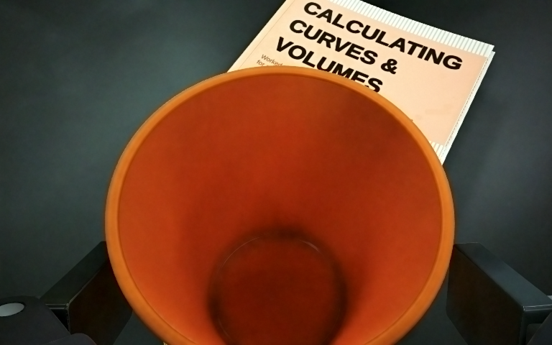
the orange cup near <343, 205> lateral offset from jaws	1.9 cm to the right
sideways and up-down end effector shift to the spot at <215, 207>	2.4 cm to the left, then 0.9 cm up
the spot at <233, 324> fingertip range	4.5 cm
sideways move to the spot at <32, 151>	20.9 cm to the left
